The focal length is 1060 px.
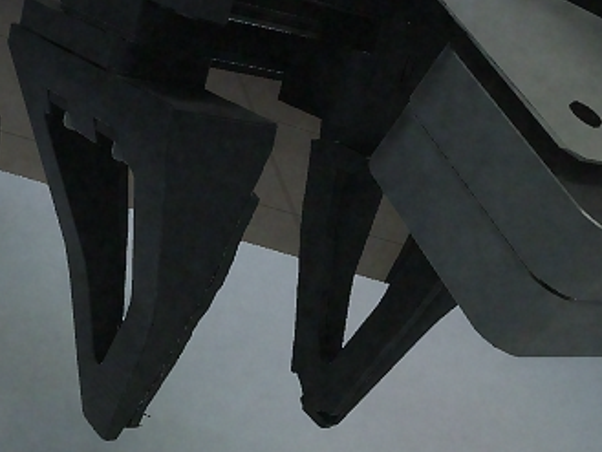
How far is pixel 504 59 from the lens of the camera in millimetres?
145

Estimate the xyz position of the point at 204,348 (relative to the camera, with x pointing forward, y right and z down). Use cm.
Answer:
(44.7, -4.1, 5.2)

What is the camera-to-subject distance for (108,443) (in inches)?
14.48

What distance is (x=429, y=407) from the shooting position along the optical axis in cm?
48.2

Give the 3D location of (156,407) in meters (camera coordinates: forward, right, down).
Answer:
(0.398, -0.055, 0.069)

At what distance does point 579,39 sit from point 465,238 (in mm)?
45

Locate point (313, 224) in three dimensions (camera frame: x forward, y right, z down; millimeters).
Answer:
(258, 3, 0)

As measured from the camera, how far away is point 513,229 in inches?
5.43

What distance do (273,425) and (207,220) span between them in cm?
25.4

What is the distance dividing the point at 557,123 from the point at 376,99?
52 millimetres

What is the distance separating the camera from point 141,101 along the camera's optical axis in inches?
6.65

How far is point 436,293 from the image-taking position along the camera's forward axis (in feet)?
0.75

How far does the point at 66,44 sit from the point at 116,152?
0.077 ft

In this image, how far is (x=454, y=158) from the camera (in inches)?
5.77

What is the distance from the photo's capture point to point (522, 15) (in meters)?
0.16

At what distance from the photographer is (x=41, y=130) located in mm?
211
